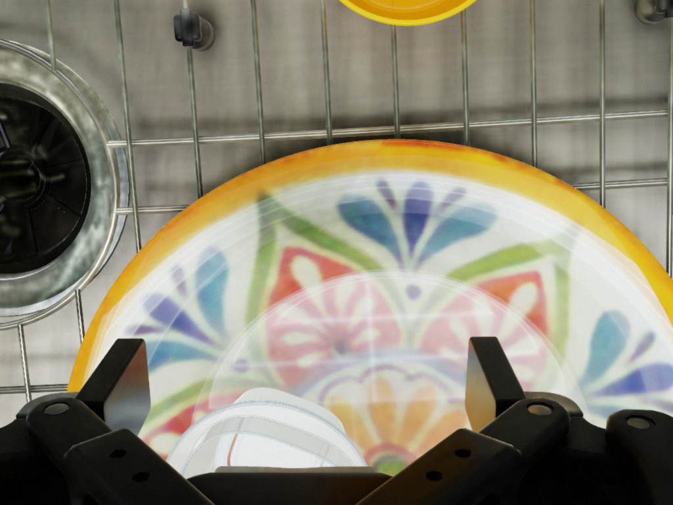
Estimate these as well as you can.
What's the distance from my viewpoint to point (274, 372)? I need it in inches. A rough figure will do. 12 inches
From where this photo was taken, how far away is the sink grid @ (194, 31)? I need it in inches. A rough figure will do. 12 inches
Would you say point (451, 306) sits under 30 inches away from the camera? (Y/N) Y
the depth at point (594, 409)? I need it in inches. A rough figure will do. 12 inches
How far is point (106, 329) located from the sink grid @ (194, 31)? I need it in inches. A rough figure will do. 5 inches
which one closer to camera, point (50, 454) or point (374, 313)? point (50, 454)
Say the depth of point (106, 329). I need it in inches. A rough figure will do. 12 inches
